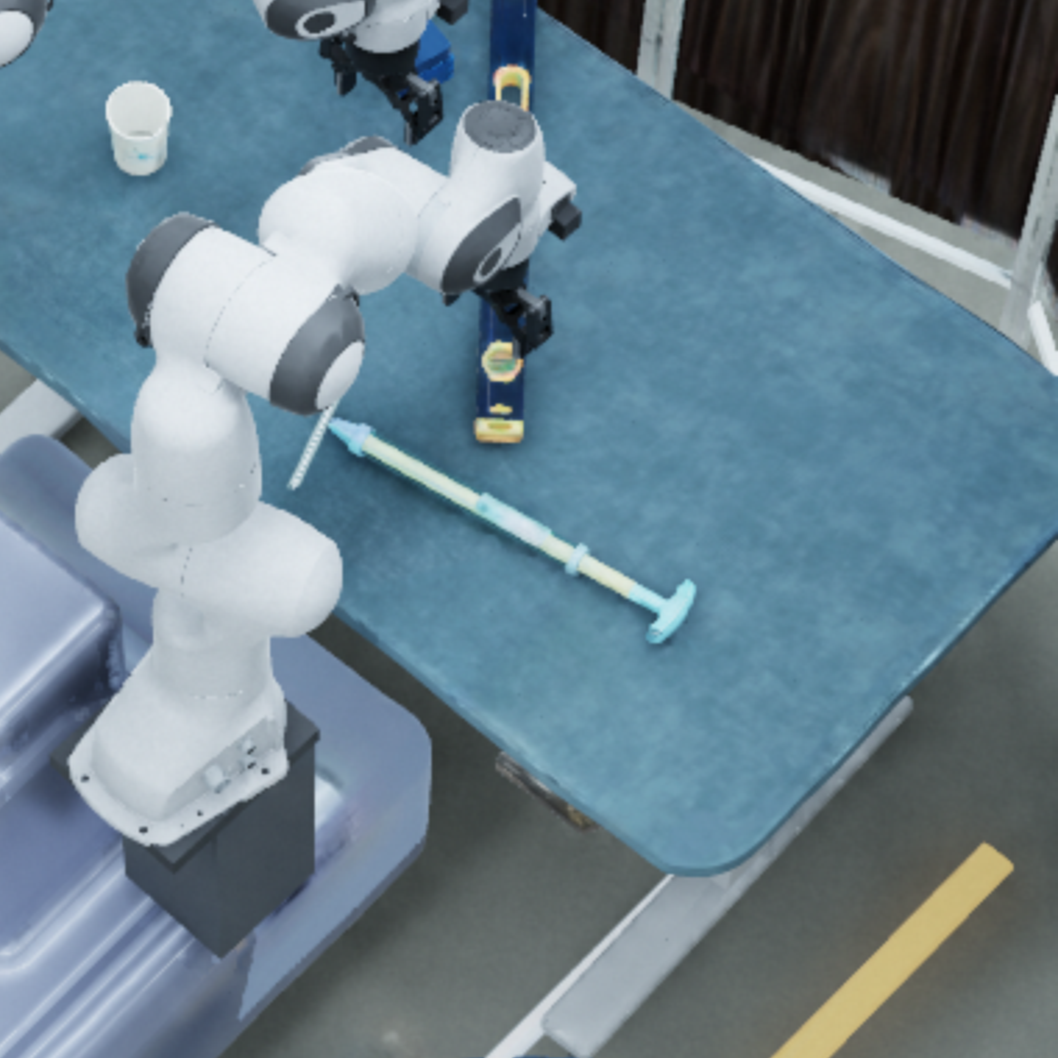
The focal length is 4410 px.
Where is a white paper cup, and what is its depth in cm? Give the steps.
Position in the image: (132, 137)
Opposite edges: (137, 80), (137, 174)
Apparent size = 174 - 80 = 94 px
True size ≈ 9.9 cm
Distance from the camera = focal length × true size / apparent size = 4410 × 9.9 / 94 = 464.5 cm
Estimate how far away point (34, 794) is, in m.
4.403
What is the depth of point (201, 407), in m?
3.744
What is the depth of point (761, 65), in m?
5.174
